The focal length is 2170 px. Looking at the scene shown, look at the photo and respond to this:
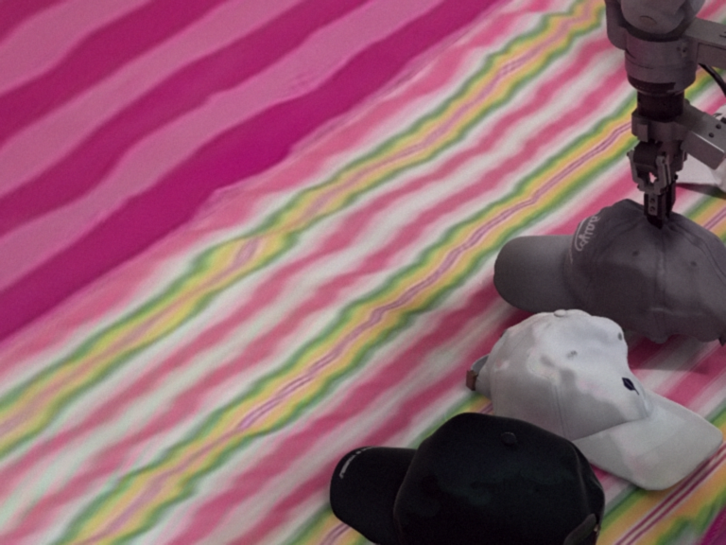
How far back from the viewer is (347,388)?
2336 millimetres

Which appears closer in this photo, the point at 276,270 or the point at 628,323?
the point at 628,323

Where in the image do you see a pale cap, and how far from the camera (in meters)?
(557, 368), 2.196 meters

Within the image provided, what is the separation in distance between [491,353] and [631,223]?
0.21m

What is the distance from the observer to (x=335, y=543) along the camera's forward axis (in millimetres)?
2098

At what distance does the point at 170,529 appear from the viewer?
2135 mm

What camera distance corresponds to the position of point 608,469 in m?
2.18

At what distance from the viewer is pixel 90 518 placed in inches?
84.89

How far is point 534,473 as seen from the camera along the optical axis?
2.02m

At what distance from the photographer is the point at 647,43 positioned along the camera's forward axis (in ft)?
7.13

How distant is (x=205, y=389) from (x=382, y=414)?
0.654 feet

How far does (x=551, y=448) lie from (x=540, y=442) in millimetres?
12

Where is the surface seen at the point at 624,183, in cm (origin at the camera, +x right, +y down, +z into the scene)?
(32.0, -10.9, 265.5)

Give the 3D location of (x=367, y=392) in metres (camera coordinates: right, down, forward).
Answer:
(0.005, 0.128, 2.329)

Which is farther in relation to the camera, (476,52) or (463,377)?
(476,52)

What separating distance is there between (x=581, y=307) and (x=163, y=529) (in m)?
0.53

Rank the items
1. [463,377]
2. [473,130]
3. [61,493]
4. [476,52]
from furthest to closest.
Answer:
[476,52], [473,130], [463,377], [61,493]

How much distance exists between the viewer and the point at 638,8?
7.018 feet
